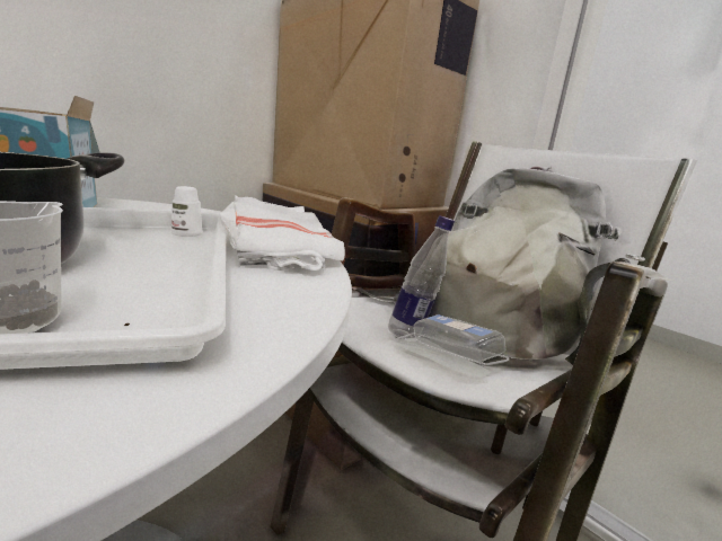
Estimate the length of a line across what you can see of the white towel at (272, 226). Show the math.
Actual span ≈ 14.9 cm
Endpoints: (223, 222), (328, 231)
Apparent span = sqrt((328 - 223)^2 + (231 - 222)^2) = 105 px
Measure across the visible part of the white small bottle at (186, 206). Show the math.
Actual span ≈ 7.2 cm
Endpoints: (186, 187), (186, 236)
Apparent span = 236 - 187 = 49 px
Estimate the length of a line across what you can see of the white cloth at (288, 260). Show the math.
Actual span ≈ 10.3 cm
Endpoints: (239, 260), (323, 260)
Apparent span = 323 - 239 = 84 px
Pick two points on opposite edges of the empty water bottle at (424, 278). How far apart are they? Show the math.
Actual span ≈ 6.1 cm
Endpoints: (407, 271), (439, 284)
Apparent span = sqrt((439 - 407)^2 + (284 - 271)^2) = 35 px
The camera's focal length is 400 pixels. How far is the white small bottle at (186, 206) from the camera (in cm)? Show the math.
Distance = focal length * actual span / apparent span = 400 * 7.2 / 49 = 58.8 cm
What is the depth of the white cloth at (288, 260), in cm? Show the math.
Distance = focal length * actual span / apparent span = 400 * 10.3 / 84 = 49.0 cm
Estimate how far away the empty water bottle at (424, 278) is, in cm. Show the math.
Distance = focal length * actual span / apparent span = 400 * 6.1 / 35 = 69.7 cm
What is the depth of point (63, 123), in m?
0.623
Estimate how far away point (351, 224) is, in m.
0.848
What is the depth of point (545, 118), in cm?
101.6
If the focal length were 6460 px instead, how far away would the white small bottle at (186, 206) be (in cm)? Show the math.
Distance = focal length * actual span / apparent span = 6460 * 7.2 / 49 = 949.2 cm
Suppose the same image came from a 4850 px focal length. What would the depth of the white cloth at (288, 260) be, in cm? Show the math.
Distance = focal length * actual span / apparent span = 4850 * 10.3 / 84 = 594.7 cm
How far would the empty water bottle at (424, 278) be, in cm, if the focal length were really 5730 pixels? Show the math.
Distance = focal length * actual span / apparent span = 5730 * 6.1 / 35 = 998.7 cm
